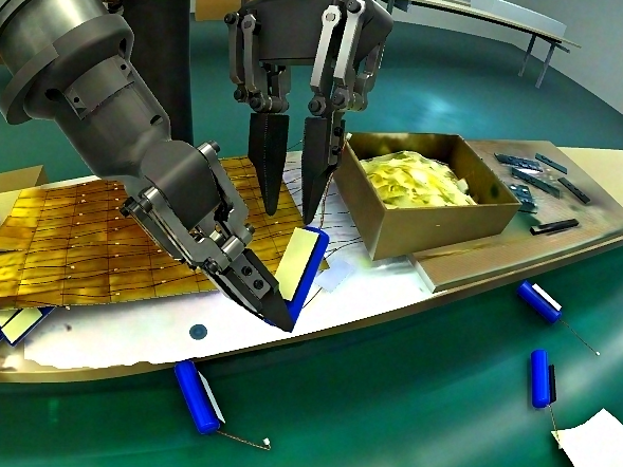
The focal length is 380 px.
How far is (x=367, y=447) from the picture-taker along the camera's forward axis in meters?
0.29

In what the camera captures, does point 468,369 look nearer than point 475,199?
Yes

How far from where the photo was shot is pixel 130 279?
351 mm

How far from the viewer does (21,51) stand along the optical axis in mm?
127

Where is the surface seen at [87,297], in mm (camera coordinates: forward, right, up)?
(319, -217, -61)

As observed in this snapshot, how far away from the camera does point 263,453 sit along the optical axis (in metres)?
0.28

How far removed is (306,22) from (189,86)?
41.9cm

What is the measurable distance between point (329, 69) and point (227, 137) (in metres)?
1.95

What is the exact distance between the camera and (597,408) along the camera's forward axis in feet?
1.04

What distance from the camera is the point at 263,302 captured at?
20.7 cm

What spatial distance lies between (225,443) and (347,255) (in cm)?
24.1

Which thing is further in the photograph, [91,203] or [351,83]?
[91,203]

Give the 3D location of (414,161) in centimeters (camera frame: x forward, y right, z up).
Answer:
(50.8, 14.3, 10.1)

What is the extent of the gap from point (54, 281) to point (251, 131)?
276mm

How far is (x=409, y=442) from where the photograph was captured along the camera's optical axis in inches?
11.68

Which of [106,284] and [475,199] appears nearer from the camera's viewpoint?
[106,284]

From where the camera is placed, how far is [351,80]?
170 mm

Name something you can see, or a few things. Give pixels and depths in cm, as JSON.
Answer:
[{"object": "flat brown board", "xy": [594, 227], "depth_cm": 51.6}, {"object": "brown cardboard box", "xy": [486, 220], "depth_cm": 42.7}]
